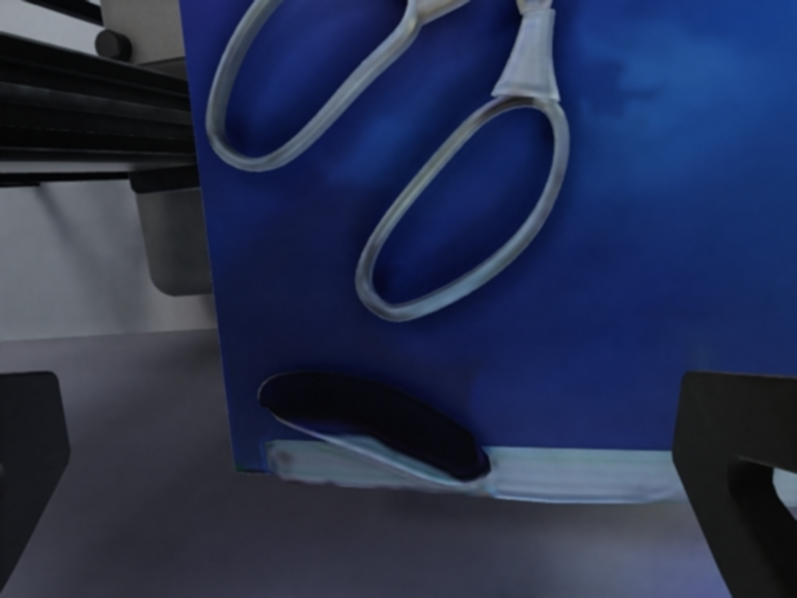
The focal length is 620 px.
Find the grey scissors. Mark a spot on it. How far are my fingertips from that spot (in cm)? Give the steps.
Where the fingertips would meet: at (370, 414), depth ≈ 9.0 cm
Grey scissors: at (525, 86), depth ≈ 18.8 cm
Ahead = object depth − fingertip depth = 18.8 − 9.0 = 9.8 cm
Right of the fingertips ≈ 4.3 cm
Down from the fingertips ≈ -8.1 cm
Straight-line distance = √(ahead² + right² + down²) = √(9.8² + 4.3² + (-8.1)²) = 13.4 cm
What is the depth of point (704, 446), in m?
0.082
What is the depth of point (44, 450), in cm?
8.5
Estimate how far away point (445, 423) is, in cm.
22.9
